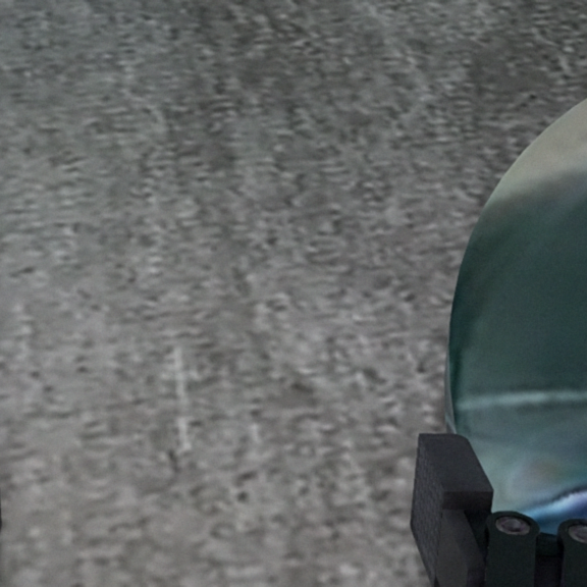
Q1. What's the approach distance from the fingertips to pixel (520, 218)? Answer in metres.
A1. 0.045 metres

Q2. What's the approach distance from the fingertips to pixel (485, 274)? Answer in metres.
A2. 0.033 metres

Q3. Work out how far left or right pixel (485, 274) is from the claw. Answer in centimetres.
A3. right by 5.3 centimetres

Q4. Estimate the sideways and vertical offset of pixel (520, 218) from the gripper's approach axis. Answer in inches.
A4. right by 2.4 inches, up by 1.3 inches

